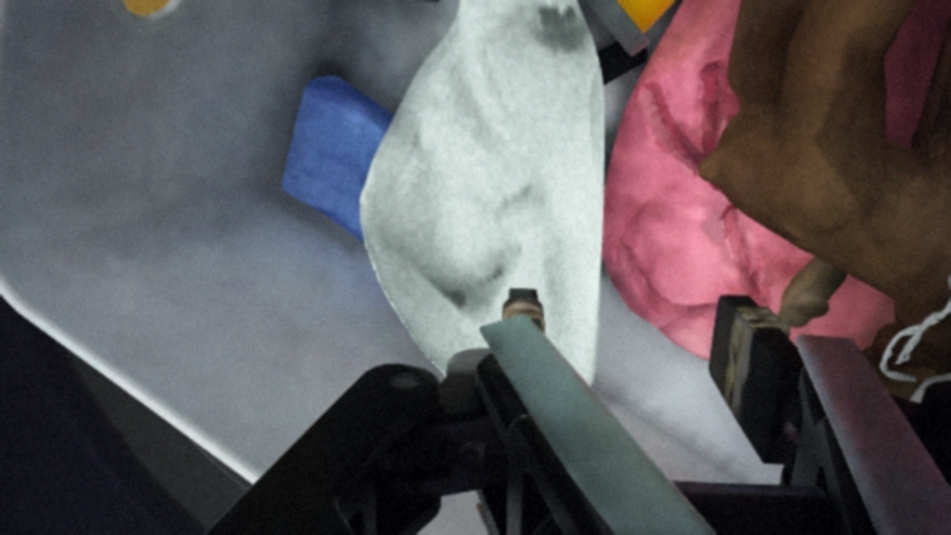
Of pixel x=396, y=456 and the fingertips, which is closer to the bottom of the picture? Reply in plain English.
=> Pixel x=396, y=456 is nearer the bottom of the picture than the fingertips.
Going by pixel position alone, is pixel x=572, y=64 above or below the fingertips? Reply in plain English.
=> In the 2D image, pixel x=572, y=64 is above the fingertips.
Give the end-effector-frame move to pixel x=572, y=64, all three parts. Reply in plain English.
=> Estimate: 0.8 centimeters to the left, 5.8 centimeters up and 8.1 centimeters forward.
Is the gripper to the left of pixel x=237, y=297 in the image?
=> No.
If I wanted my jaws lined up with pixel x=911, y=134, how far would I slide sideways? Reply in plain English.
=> I'd say 11.0 centimeters to the right.
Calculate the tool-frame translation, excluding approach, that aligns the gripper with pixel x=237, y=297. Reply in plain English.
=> To center pixel x=237, y=297 on the tool axis, the gripper moves 13.6 centimeters to the left and 3.2 centimeters down.
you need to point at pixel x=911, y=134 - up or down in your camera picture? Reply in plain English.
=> The gripper should go up.
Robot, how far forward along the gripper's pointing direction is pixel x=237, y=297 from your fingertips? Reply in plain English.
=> 9.2 centimeters in the pointing direction.
